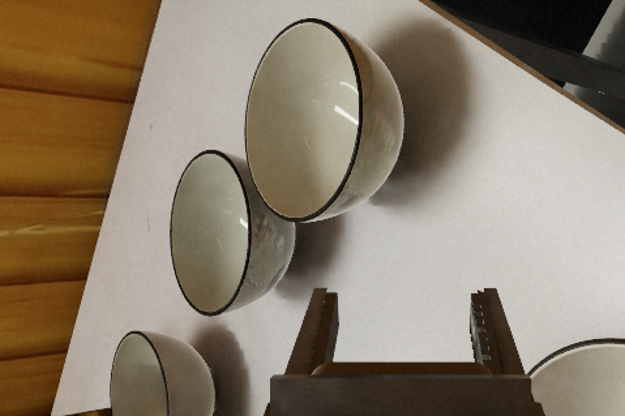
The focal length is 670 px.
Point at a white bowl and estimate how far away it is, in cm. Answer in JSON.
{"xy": [172, 377], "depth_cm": 50.9}
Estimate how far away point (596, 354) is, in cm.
26.1
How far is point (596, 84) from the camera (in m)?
1.02
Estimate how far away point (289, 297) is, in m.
0.50
